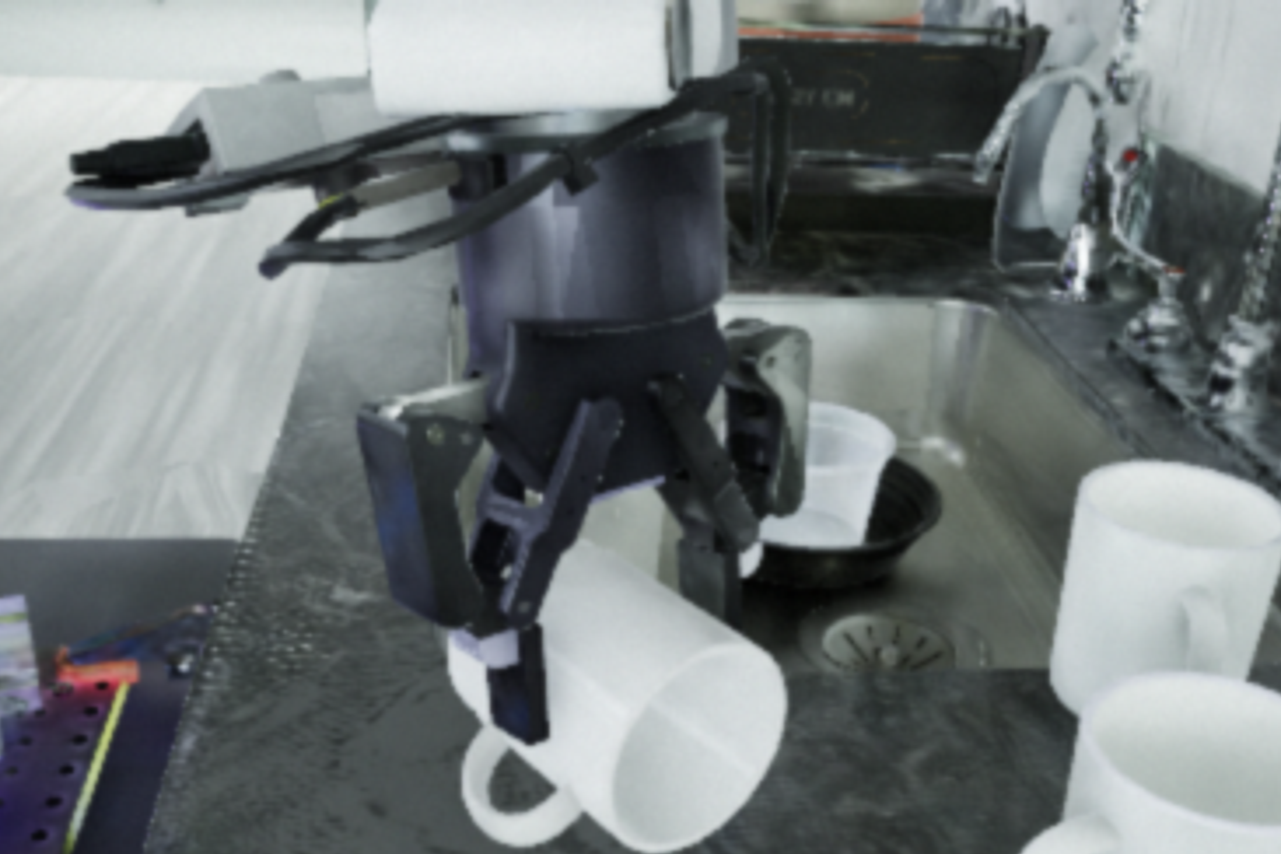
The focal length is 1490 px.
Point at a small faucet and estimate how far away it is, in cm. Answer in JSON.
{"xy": [1086, 246], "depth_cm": 106.2}
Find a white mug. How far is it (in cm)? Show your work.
Pixel: (649, 768)
Endpoints: (514, 846), (679, 595)
Apparent span = sqrt((679 - 514)**2 + (846 - 595)**2) = 300 px
Physical span ~ 8.7 cm
Depth = focal length * physical span / apparent span = 1490 * 8.7 / 300 = 43.2 cm
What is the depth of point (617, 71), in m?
0.310
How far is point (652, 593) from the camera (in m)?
0.445
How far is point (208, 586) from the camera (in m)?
0.887
